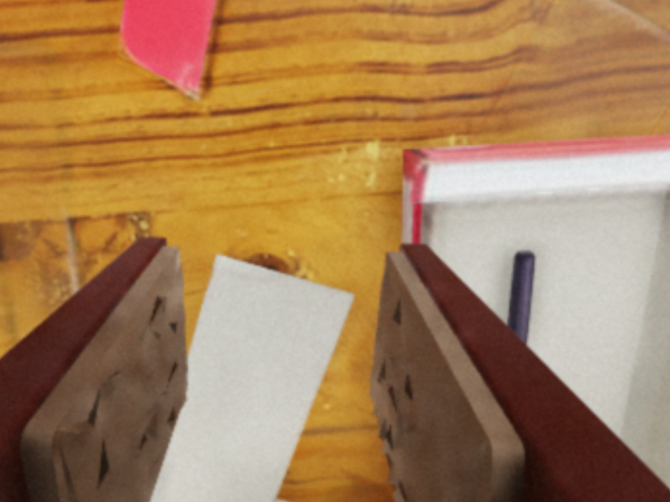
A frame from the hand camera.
is the purple pen @ <523, 256> behind the spot at pixel <134, 311> depth-wise
Yes
Range to the spot at pixel <641, 344>? (in mm)
200
In the actual world, the purple pen @ <523, 256> is how far from the spot at pixel <279, 318>? (in mm)
84
Please give distance of the spot at pixel <641, 344> from the spot at pixel <134, 311>. (in mm)
204
How far are the spot at pixel <345, 318> and the spot at pixel <574, 214> from each other? (in mm)
84
Does the spot at pixel <574, 214> sit beyond the 300 millimeters mark from the camera?
No
